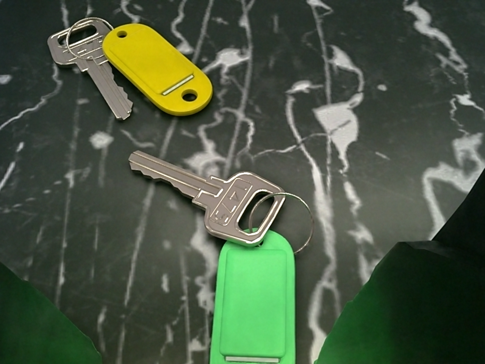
Lining up the fingers on pixel (343, 142) means moving them 4.0 centimetres to the right and 2.8 centimetres up.
To bring the fingertips to pixel (357, 245), the gripper must move 4.0 centimetres to the right, 0.1 centimetres up and 5.6 centimetres forward.
The end effector points straight at pixel (337, 6) after shifting 4.5 centimetres to the right and 7.9 centimetres up.
